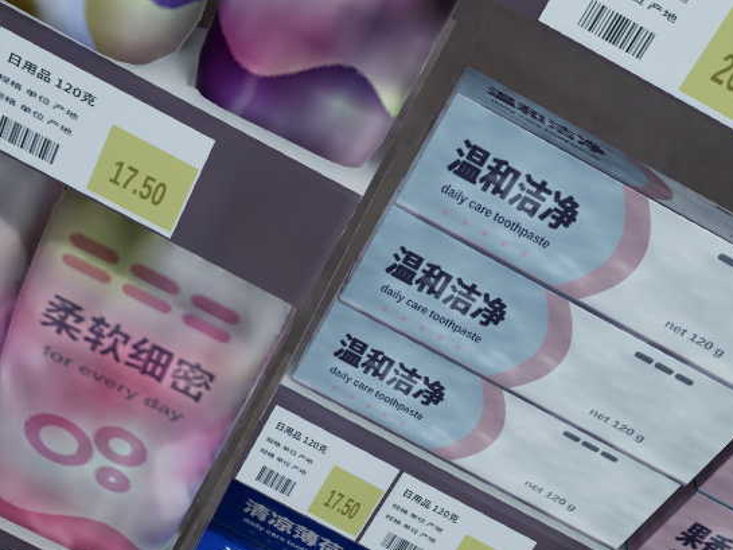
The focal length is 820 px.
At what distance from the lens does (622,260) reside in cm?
31.2

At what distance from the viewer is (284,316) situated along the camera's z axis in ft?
1.235

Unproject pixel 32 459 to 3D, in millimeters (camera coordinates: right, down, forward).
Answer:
(-173, 95, 427)

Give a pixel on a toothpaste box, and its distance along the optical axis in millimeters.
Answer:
(435, 299), 336 millimeters

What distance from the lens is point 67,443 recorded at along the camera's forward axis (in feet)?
1.367

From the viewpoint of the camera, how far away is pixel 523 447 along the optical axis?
0.363 metres

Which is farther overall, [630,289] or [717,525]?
[717,525]

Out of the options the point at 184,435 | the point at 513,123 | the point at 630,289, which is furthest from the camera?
the point at 184,435

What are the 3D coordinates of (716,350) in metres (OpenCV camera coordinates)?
(0.136, 0.029, 0.322)

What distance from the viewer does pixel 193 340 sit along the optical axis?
14.72 inches

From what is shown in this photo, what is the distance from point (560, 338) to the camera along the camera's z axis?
0.332 metres

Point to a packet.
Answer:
[273,49]

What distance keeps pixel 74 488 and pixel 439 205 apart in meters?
0.256

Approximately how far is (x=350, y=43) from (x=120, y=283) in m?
0.153

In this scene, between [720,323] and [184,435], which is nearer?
[720,323]

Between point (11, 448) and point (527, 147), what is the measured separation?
305 mm

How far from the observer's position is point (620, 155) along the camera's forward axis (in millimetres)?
325

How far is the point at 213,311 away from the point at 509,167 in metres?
0.147

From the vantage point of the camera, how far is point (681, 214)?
0.300m
